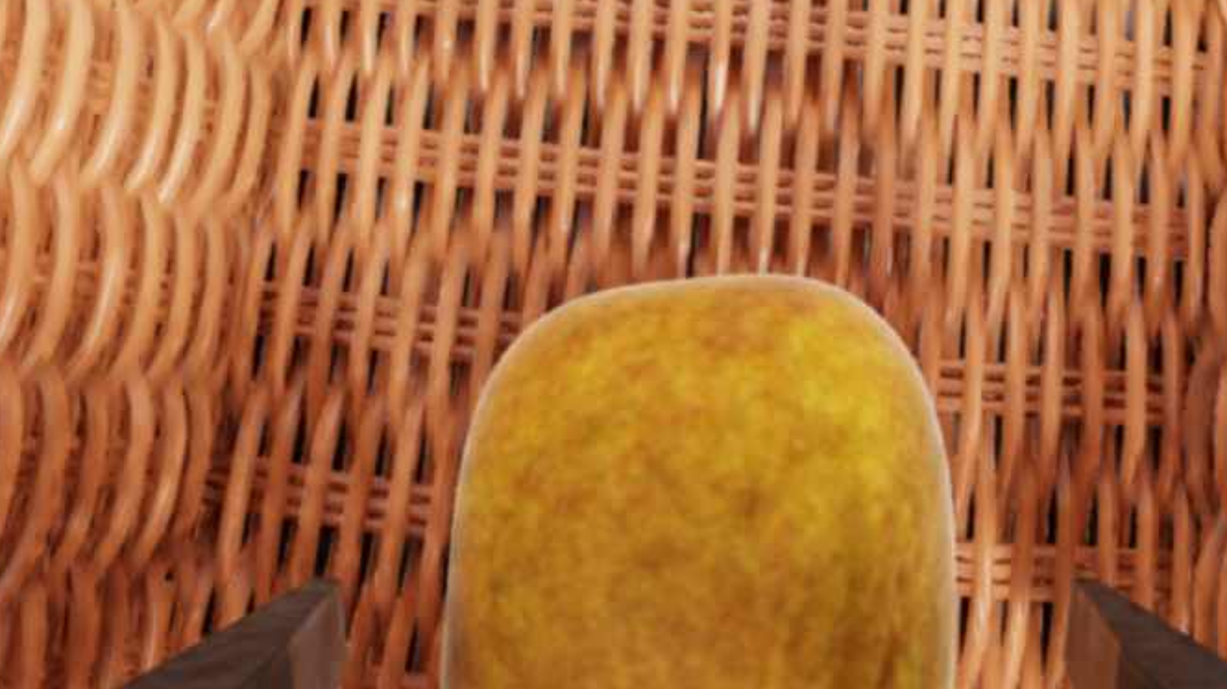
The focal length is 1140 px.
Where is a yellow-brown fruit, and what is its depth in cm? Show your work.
Position in the image: (697, 492)
Edge pixels: (445, 615), (954, 615)
Span in the image = 954 − 445 = 509 px
Actual span ≈ 5.1 cm
Distance from the camera = focal length × actual span / span in the image = 1140 × 5.1 / 509 = 11.4 cm
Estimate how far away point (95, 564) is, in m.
0.134
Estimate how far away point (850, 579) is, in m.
0.108
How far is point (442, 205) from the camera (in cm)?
15.1
